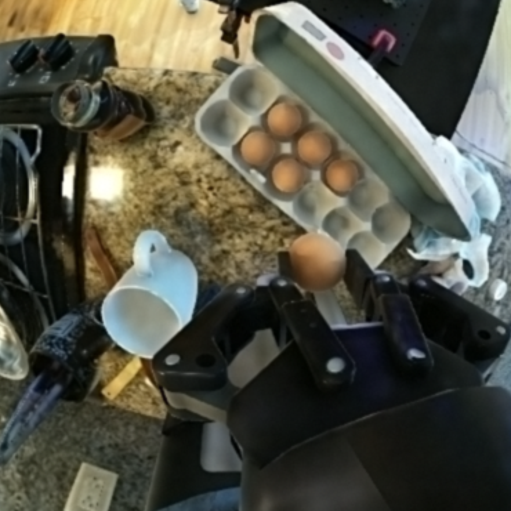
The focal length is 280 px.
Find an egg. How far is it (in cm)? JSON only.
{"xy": [310, 260], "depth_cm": 15.3}
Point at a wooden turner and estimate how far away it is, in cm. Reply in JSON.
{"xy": [104, 268], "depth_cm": 34.2}
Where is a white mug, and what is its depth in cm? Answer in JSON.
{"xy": [133, 318], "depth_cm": 29.4}
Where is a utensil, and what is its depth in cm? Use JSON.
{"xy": [51, 395], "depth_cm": 20.9}
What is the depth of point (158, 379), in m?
0.072
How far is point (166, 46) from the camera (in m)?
1.003
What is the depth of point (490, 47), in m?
1.027
